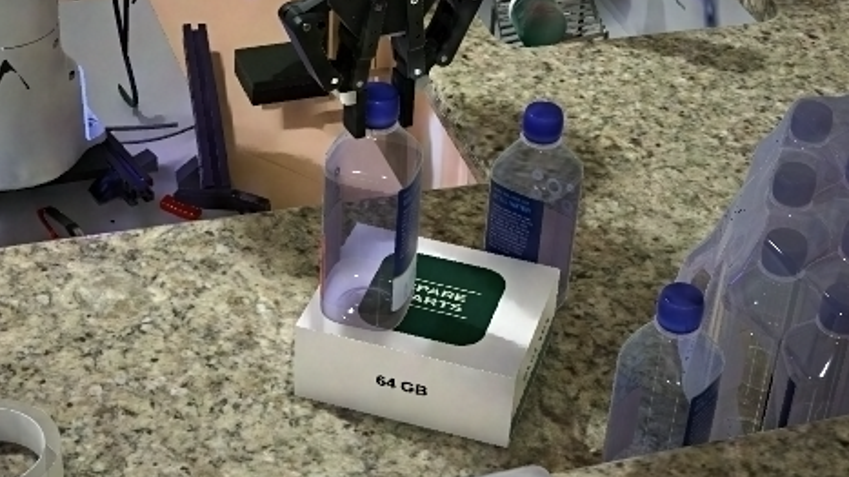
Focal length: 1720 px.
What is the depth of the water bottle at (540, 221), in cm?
133.8
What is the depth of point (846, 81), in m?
1.71
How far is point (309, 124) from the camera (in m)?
1.78
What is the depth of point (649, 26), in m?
2.17
